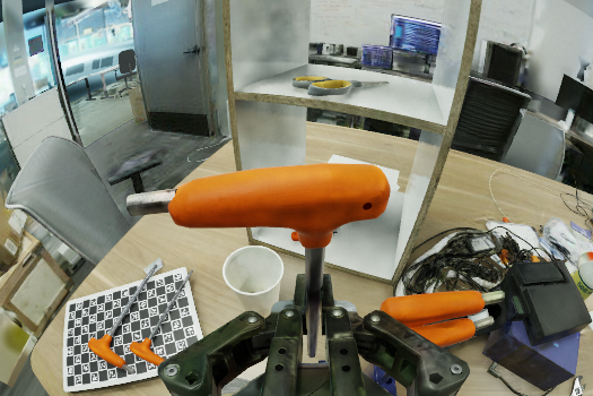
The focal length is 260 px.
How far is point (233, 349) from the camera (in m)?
0.113
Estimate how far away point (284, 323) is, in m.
0.115
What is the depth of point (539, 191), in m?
0.765
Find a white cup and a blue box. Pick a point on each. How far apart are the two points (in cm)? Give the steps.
White cup: at (258, 289), depth ≈ 43.9 cm
Blue box: at (538, 369), depth ≈ 25.5 cm
Gap in the image plane ≈ 48.8 cm
Depth gap = 43.9 - 25.5 = 18.4 cm
Distance = sqrt(gap in the image plane^2 + depth gap^2) = sqrt(48.8^2 + 18.4^2) = 52.2 cm
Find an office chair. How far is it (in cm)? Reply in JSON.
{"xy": [78, 190], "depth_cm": 56.9}
